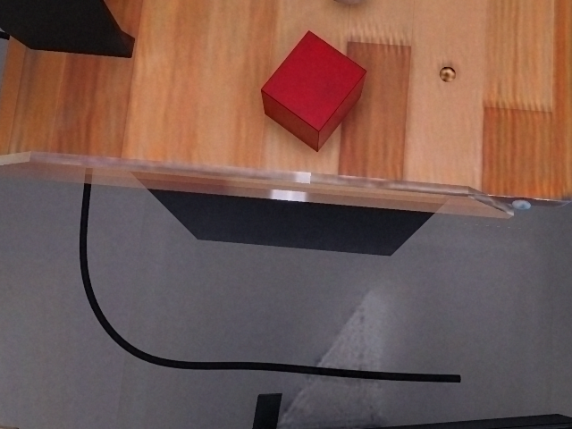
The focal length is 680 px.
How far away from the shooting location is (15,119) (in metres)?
0.294

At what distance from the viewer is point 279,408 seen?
2.498 feet

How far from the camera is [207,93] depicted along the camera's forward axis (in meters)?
0.294

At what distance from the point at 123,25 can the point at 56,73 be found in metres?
0.036

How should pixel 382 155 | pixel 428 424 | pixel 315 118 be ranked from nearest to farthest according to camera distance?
pixel 315 118 → pixel 382 155 → pixel 428 424

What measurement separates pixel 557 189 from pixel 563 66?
0.055 metres

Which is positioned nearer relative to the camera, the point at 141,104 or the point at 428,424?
the point at 141,104

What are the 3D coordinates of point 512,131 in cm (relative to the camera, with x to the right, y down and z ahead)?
(9.6, -3.5, 28.8)

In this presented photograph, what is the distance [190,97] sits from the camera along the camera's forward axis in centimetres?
29.4

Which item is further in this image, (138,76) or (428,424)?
(428,424)

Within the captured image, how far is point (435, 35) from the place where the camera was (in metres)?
0.297

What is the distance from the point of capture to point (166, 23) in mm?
300

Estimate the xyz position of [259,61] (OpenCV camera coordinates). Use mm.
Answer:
(-11, -67, 296)

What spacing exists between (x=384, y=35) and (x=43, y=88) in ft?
0.494

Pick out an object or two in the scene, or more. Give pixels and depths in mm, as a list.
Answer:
- red cube (326, 80): 263 mm

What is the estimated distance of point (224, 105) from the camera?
11.53 inches

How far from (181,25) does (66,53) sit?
5.2 cm

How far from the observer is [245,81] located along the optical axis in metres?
0.295
